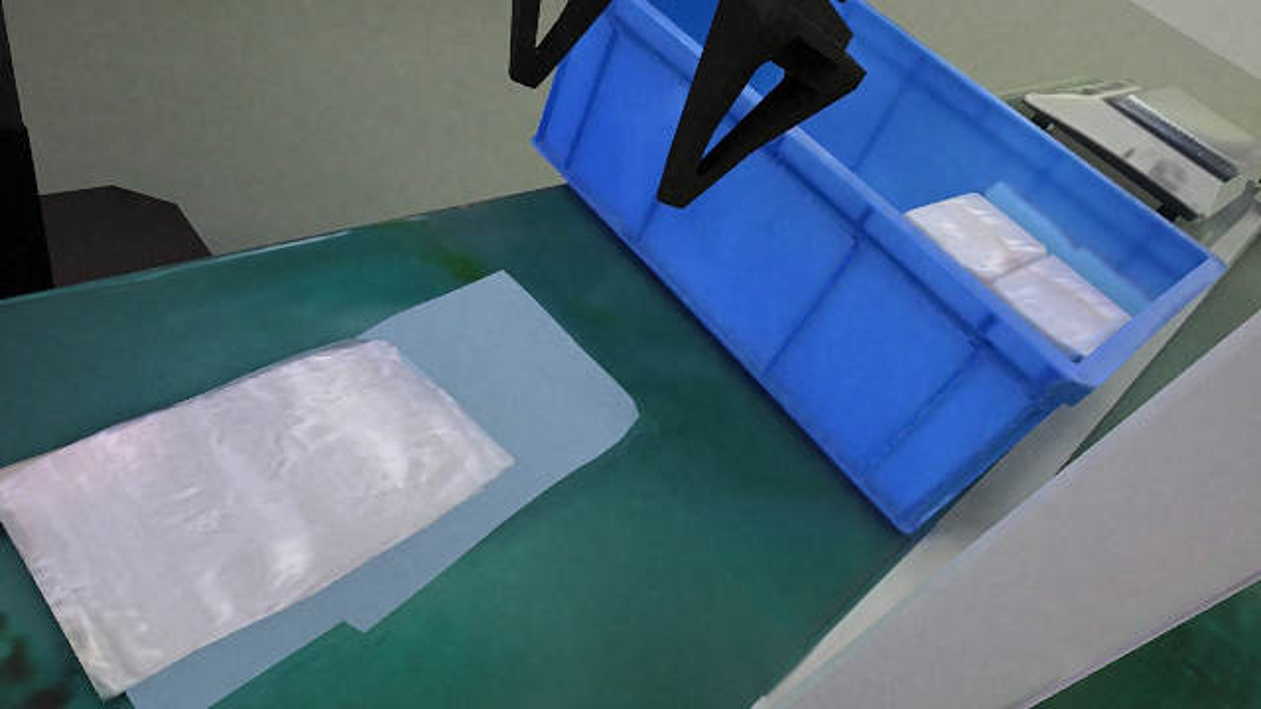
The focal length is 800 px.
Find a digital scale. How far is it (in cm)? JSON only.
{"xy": [1157, 144], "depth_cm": 118.1}
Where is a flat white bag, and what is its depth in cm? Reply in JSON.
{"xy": [160, 501], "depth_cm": 36.1}
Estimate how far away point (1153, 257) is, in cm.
67.3
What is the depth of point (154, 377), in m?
0.421
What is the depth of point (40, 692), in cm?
31.1
